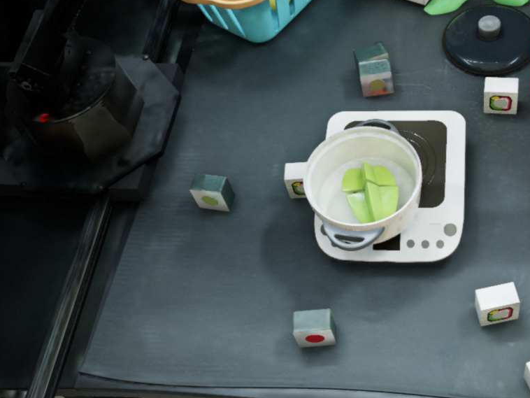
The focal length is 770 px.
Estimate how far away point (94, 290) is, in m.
0.820
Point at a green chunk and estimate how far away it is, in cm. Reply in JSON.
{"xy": [366, 199], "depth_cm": 75.2}
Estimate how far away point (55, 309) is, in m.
0.790
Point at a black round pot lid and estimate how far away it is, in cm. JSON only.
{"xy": [498, 43], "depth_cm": 91.9}
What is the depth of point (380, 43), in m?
0.911
